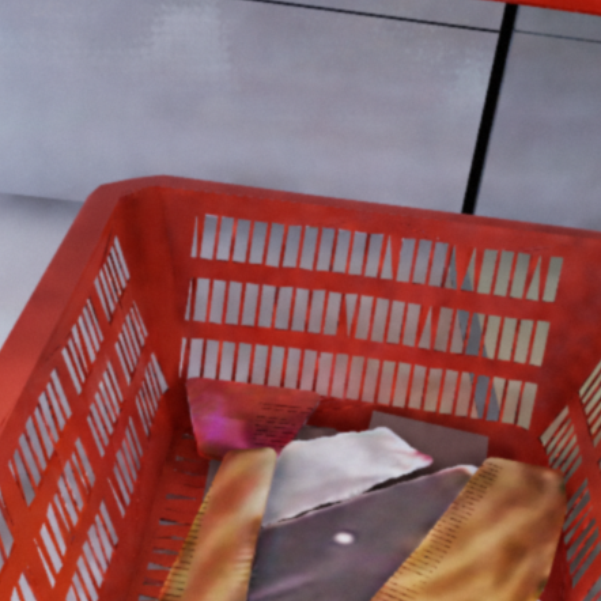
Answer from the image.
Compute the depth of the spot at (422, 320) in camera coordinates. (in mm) 565
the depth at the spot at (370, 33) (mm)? 727
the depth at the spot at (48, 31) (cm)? 73
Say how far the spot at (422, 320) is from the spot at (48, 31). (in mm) 339
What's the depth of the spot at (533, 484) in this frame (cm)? 51
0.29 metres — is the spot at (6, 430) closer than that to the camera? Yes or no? No.
